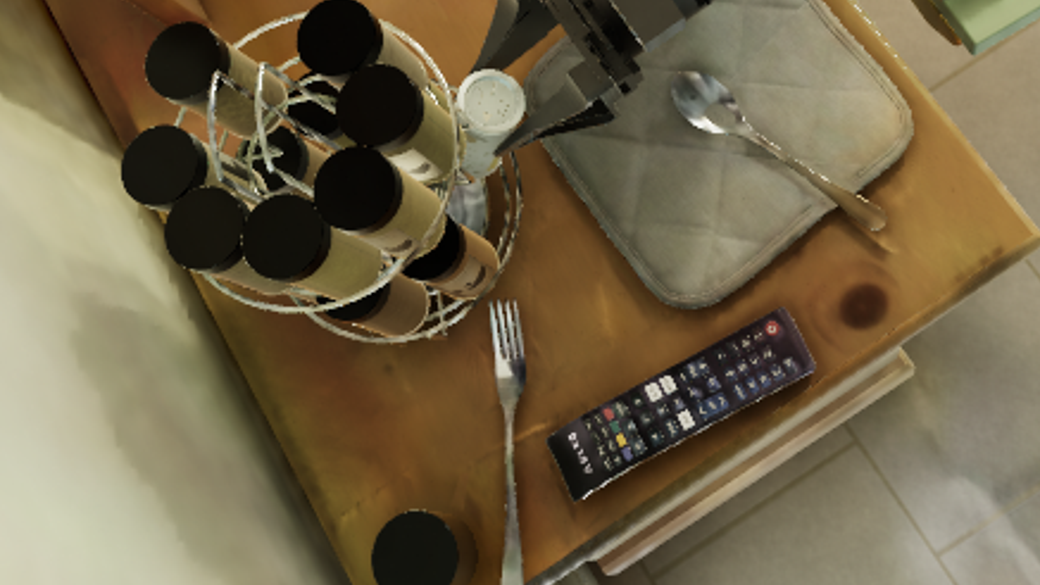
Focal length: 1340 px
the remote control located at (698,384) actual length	0.172 metres
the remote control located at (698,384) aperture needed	0.042 metres
